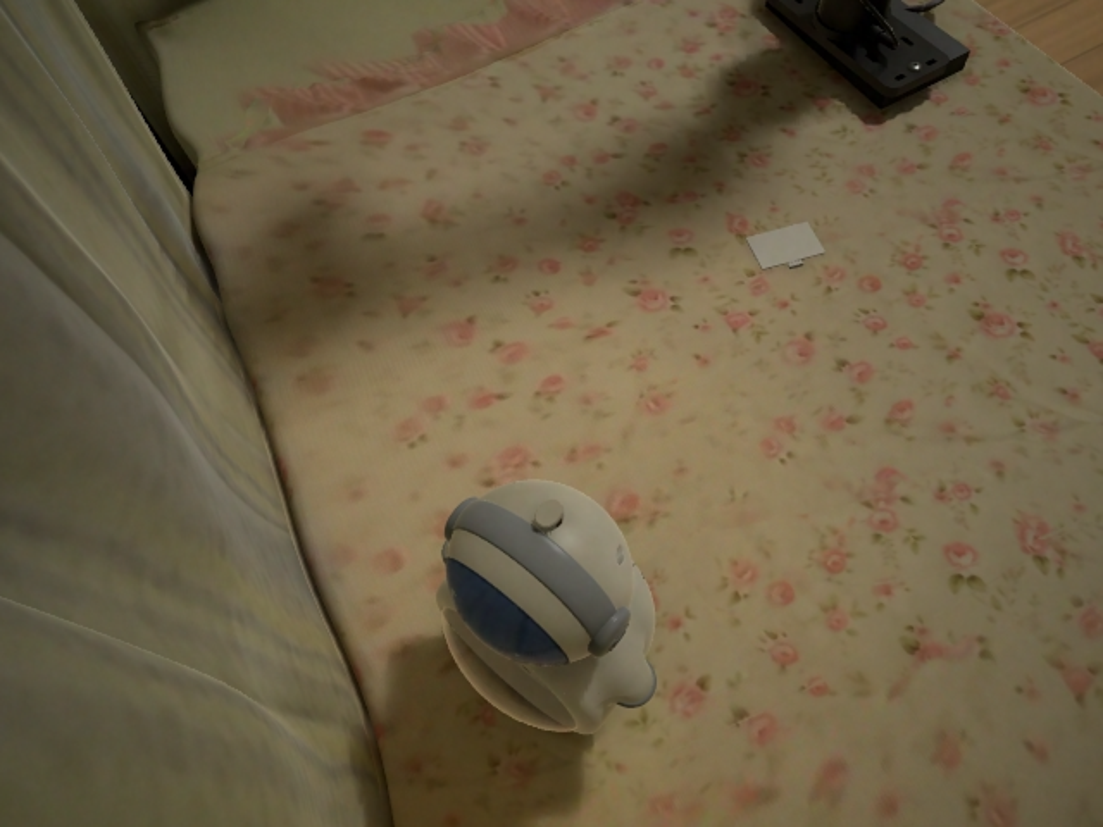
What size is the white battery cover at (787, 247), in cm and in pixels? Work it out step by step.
True size ≈ 5.6 cm
Opposite edges: (755, 256), (818, 239)
Size in the image = √((818 − 755)² + (256 − 239)²) = 65 px
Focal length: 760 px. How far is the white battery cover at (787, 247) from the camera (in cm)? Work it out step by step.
Depth = focal length × true size / size in the image = 760 × 5.6 / 65 = 65.5 cm
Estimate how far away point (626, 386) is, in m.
0.586
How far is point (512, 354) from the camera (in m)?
0.612
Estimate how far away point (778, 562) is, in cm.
51.1
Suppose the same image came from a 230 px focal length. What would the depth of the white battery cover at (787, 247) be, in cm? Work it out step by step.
Depth = focal length × true size / size in the image = 230 × 5.6 / 65 = 19.8 cm
